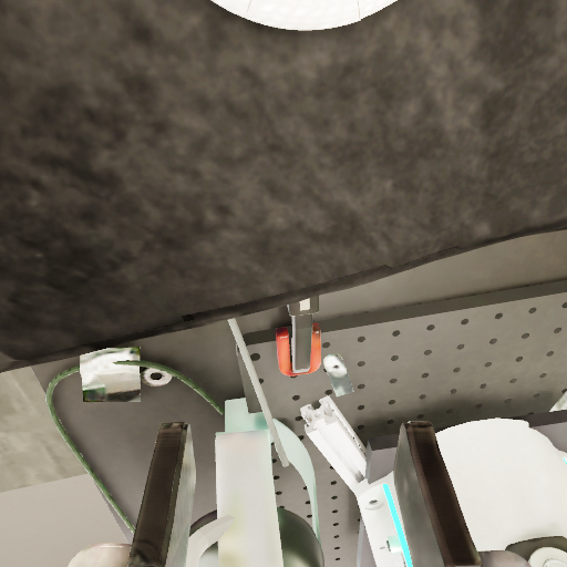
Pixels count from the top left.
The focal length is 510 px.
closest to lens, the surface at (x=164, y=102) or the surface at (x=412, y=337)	the surface at (x=164, y=102)
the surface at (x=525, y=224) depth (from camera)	232 mm
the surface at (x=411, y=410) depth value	423 mm
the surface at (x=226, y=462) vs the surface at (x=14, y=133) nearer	the surface at (x=14, y=133)
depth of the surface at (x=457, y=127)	200 mm
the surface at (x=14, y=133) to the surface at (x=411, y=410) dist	352 mm
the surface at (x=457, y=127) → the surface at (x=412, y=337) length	200 mm
